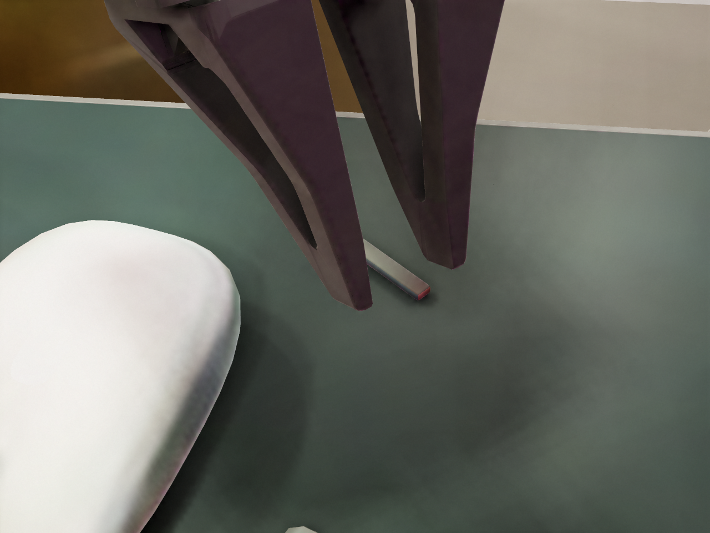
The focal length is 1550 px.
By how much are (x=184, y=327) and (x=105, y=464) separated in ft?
0.132

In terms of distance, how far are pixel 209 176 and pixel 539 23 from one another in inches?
49.81

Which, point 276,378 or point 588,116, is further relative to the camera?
point 588,116

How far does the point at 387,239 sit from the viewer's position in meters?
0.411

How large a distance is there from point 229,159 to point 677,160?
12.5 cm

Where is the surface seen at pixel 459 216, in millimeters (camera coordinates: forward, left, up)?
(316, -21, 10)

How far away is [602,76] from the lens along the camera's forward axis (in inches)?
62.34

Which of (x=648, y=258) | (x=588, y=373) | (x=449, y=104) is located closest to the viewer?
(x=449, y=104)

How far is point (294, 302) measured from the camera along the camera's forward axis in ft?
1.298

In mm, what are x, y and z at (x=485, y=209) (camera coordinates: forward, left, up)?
(418, -35, 15)

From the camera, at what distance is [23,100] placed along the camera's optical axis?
1.500ft

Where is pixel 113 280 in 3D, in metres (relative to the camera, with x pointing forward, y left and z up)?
(0.363, 0.057, -0.003)

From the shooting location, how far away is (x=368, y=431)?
14.38 inches

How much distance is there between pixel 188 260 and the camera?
14.69 inches

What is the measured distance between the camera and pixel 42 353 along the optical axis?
1.140 ft

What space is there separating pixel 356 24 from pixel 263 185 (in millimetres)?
40

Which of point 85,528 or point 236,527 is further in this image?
point 236,527

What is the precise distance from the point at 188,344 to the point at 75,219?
0.268 ft

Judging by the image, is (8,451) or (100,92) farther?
(100,92)

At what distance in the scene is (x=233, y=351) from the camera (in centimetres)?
36.7

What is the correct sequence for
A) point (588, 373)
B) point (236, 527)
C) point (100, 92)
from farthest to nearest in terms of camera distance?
1. point (100, 92)
2. point (588, 373)
3. point (236, 527)

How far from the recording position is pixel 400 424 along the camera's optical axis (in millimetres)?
366

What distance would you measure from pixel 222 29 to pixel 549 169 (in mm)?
179
